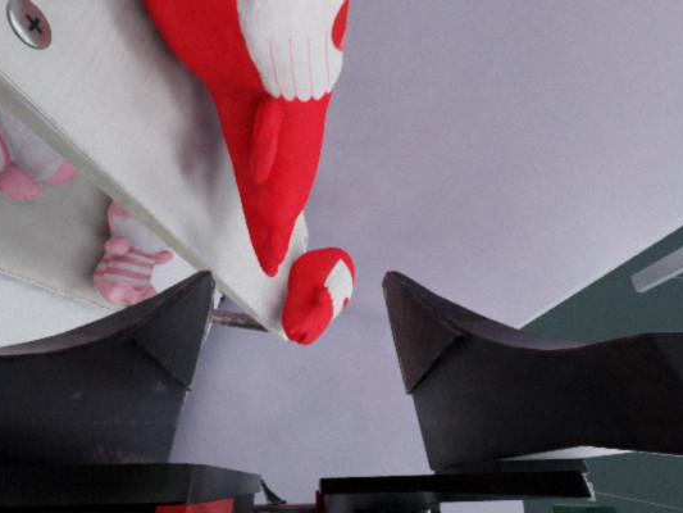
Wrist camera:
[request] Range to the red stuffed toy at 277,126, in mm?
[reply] The red stuffed toy at 277,126 sits about 156 millimetres away.
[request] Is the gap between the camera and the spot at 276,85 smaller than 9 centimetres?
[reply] Nope
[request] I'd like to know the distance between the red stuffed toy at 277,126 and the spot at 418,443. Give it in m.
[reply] Approximately 0.965 metres.
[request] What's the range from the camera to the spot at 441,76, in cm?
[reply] I'd estimate 37.1 centimetres.
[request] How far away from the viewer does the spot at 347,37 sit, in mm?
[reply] Somewhere near 346 millimetres.
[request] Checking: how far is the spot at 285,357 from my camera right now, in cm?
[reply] It's about 100.2 centimetres away.
